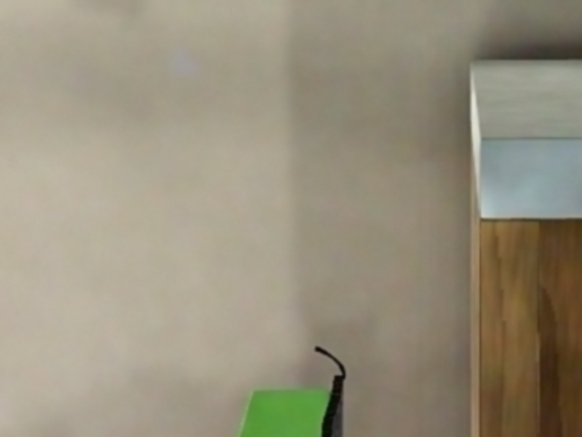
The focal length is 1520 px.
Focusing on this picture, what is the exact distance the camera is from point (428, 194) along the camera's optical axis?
199 millimetres

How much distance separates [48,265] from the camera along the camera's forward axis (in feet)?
0.68

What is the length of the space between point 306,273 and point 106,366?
0.03 m

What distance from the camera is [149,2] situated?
19.6 centimetres

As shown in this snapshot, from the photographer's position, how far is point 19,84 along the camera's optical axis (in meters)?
0.20

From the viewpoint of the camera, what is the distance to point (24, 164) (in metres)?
0.20

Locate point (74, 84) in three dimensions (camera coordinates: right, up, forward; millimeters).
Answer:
(-28, 17, 200)

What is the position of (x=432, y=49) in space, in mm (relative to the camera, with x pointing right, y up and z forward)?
(18, 22, 194)

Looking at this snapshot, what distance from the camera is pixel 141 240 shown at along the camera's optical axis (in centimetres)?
20.4

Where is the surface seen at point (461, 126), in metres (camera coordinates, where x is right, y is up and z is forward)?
(0.022, 0.012, 0.196)

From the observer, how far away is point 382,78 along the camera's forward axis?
0.642 ft

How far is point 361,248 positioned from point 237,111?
2.4 centimetres

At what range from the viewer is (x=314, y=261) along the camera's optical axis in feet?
0.67

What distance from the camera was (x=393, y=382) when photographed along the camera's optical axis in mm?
206
